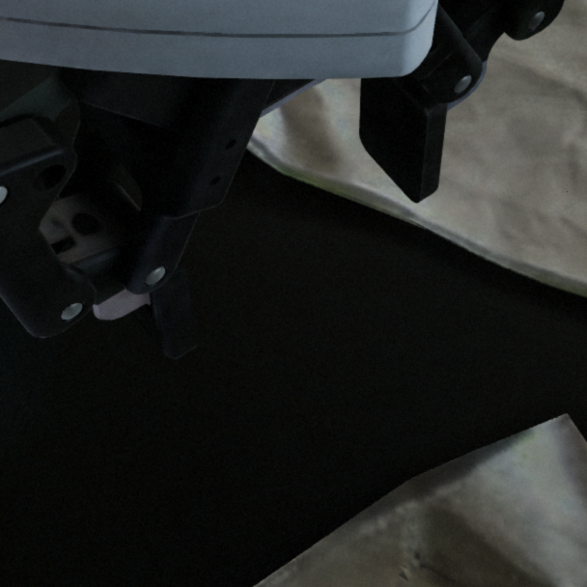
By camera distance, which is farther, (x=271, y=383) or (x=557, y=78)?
(x=557, y=78)

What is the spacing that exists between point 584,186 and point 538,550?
0.118 m

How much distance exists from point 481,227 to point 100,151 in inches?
7.40

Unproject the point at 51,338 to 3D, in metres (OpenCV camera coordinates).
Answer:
(-0.069, 0.013, 0.457)

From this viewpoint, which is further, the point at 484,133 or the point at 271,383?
the point at 484,133

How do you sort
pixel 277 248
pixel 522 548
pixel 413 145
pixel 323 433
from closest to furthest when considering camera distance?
1. pixel 413 145
2. pixel 522 548
3. pixel 323 433
4. pixel 277 248

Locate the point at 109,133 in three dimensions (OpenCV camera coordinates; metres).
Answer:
(-0.033, -0.029, 0.291)

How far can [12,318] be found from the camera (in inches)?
18.13

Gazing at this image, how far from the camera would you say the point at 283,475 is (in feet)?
1.428

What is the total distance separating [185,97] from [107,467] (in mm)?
190

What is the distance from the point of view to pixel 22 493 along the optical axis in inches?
17.11

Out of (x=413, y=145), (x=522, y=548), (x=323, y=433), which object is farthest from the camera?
(x=323, y=433)

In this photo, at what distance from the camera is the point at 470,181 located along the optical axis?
474mm

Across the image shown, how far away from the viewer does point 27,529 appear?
43.0 centimetres

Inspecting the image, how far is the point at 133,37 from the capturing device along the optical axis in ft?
0.487

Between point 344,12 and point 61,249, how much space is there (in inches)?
6.24

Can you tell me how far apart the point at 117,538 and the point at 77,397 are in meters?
0.043

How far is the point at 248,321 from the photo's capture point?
45.8cm

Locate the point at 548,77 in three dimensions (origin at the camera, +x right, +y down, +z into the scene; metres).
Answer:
(0.078, -0.066, 0.492)

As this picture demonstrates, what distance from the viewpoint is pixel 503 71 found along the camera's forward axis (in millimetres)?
495

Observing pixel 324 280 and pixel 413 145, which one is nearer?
pixel 413 145

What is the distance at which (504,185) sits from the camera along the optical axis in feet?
1.555
